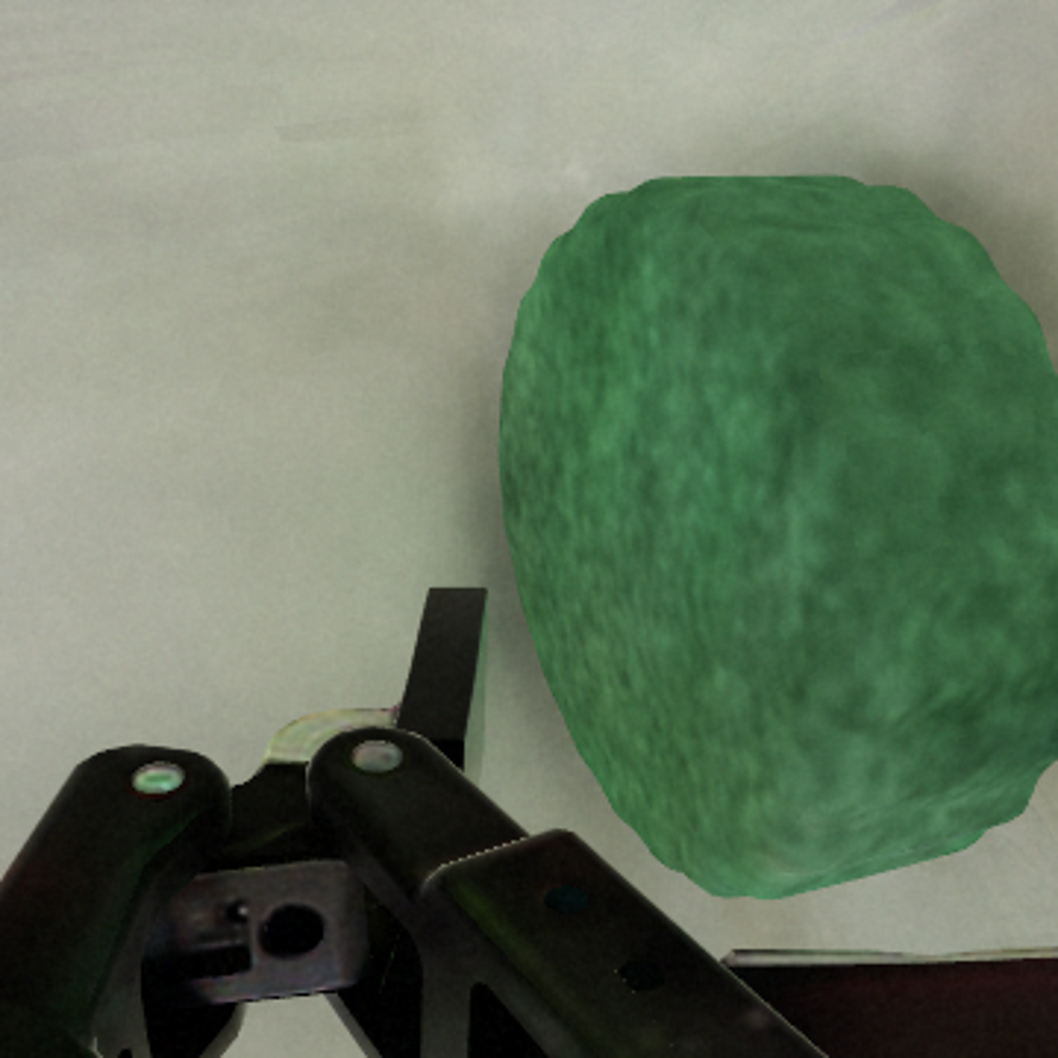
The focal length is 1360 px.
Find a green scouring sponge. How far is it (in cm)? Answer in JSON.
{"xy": [859, 427], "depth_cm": 13.7}
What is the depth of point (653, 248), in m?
0.167
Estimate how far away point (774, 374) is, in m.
0.145
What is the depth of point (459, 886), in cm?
9.2
